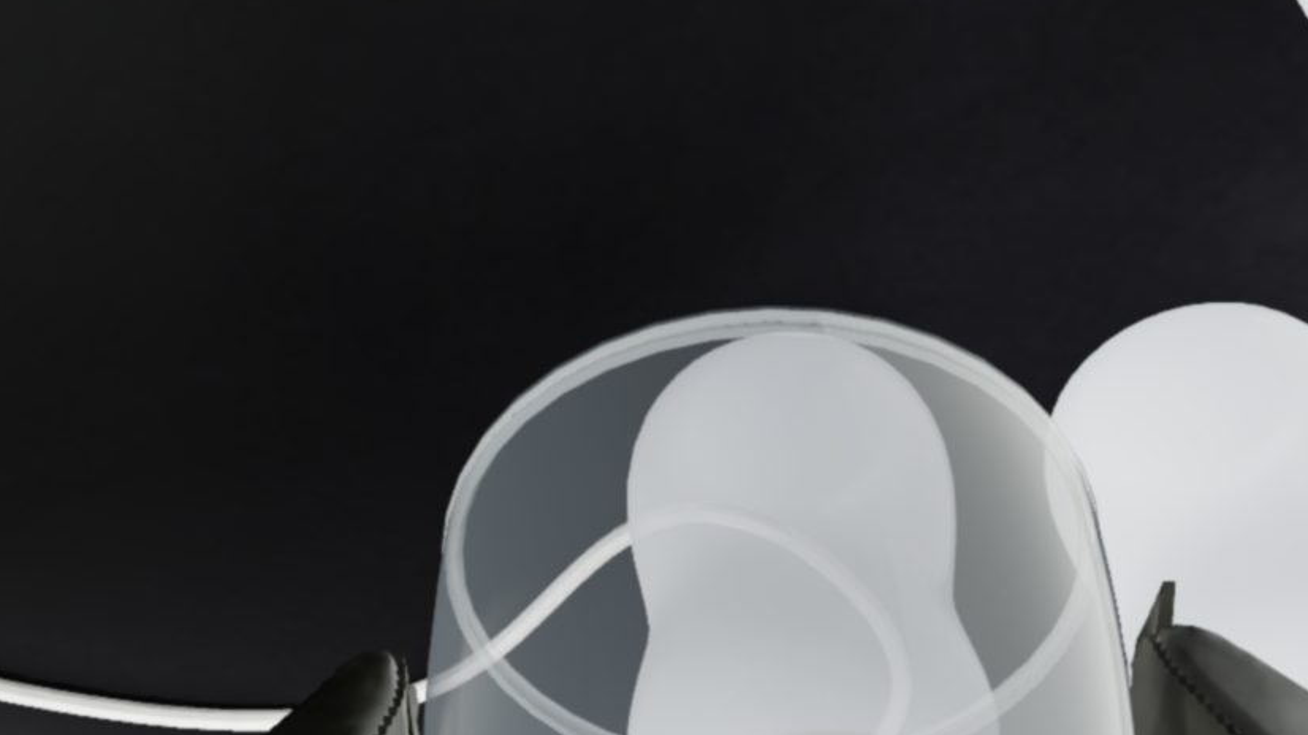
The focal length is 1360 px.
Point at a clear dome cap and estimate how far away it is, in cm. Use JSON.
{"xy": [790, 645], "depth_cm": 6.4}
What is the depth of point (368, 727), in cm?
7.1
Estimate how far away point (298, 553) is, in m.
0.257
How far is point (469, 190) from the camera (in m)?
0.209
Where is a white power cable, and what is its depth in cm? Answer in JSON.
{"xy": [38, 700], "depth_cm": 27.6}
